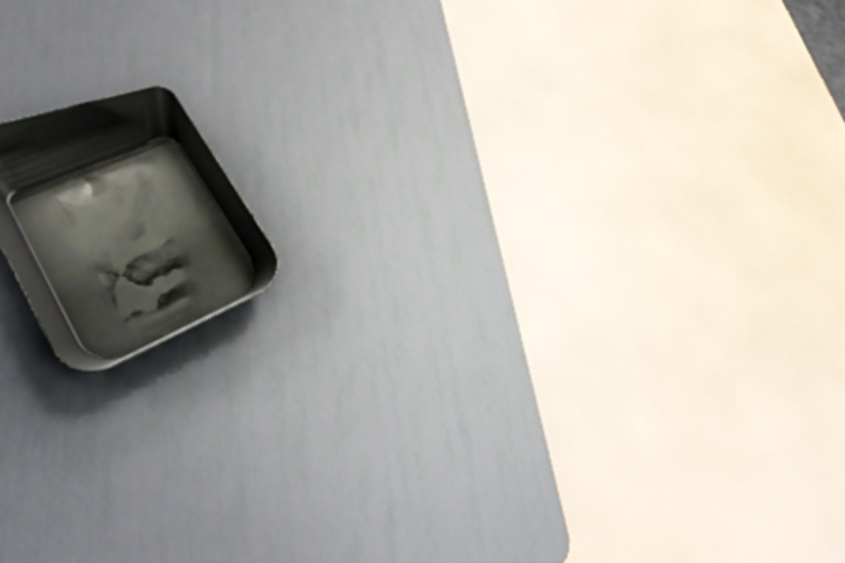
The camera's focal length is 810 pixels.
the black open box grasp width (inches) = 4.6
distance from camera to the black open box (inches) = 17.8
